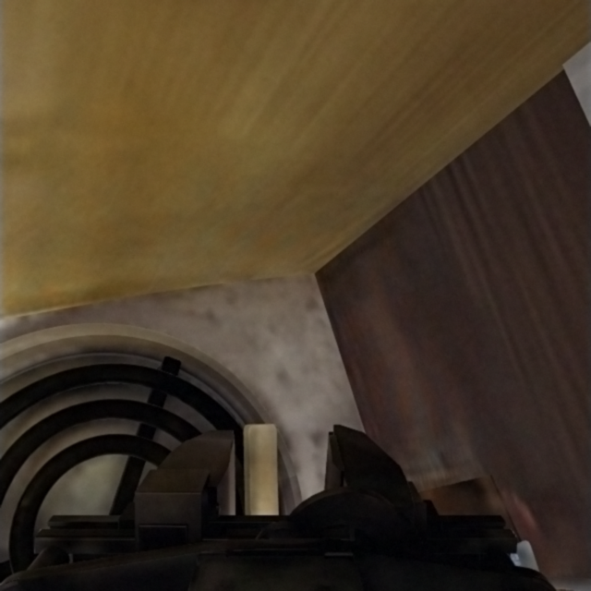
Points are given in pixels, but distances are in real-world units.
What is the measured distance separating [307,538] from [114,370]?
0.104 metres

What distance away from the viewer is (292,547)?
105mm

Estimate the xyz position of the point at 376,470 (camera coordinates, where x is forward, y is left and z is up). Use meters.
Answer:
(0.133, -0.018, -0.038)

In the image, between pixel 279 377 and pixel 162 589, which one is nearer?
pixel 162 589

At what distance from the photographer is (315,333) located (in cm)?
25.3

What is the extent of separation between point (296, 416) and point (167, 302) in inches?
2.63

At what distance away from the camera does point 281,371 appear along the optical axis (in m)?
0.240

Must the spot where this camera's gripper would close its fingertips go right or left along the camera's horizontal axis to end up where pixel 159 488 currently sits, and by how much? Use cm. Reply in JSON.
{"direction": "left", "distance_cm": 2.4}

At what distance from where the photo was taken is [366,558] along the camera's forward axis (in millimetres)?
105

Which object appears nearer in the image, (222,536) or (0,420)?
(222,536)

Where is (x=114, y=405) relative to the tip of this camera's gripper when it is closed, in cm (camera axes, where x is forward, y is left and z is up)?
(1.7, 5.3, 1.4)

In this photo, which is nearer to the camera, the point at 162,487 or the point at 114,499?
the point at 162,487

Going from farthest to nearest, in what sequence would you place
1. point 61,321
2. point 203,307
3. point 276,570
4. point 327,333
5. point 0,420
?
1. point 327,333
2. point 203,307
3. point 61,321
4. point 0,420
5. point 276,570

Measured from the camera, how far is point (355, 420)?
24.7 cm

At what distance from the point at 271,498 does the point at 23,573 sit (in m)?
0.089

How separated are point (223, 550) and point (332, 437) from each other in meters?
0.055

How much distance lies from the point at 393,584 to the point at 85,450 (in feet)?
0.356

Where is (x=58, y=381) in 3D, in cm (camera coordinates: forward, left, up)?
(18.2, 7.2, -2.6)

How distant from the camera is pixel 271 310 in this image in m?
0.248

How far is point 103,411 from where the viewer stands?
0.186 m

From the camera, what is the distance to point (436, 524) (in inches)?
4.91

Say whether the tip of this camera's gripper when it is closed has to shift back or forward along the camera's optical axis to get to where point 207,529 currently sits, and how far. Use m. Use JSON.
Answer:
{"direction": "back", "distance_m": 0.045}

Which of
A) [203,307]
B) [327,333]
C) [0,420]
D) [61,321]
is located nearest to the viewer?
[0,420]

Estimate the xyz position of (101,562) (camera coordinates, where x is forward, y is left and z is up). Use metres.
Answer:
(0.107, 0.034, -0.047)

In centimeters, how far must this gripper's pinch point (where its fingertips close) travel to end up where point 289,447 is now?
6.0

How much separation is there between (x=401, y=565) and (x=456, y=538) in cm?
2.2

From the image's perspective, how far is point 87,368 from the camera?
18.8 cm
